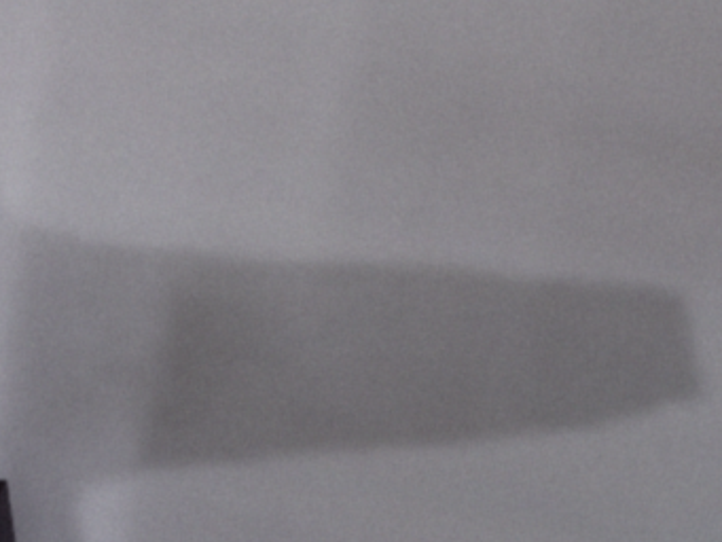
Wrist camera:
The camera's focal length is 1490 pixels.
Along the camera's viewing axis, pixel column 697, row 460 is 0.146 m out.
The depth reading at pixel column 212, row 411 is 0.144 m.
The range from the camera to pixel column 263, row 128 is 0.142 m.
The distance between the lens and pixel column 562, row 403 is 0.145 m.
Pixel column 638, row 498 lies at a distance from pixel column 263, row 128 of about 0.051 m.
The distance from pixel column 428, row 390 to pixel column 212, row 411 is 0.021 m.
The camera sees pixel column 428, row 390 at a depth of 0.145 m.
